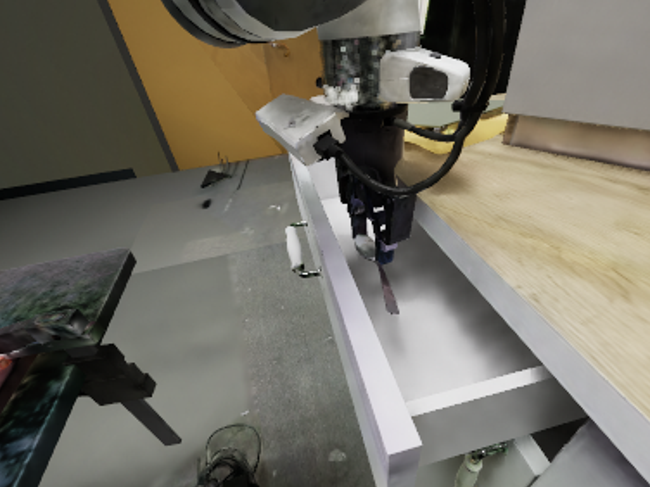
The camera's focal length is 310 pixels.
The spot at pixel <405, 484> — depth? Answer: Approx. 17.5 cm.
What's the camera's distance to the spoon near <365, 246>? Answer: Approx. 41.2 cm.
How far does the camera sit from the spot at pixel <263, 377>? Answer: Approx. 115.6 cm.
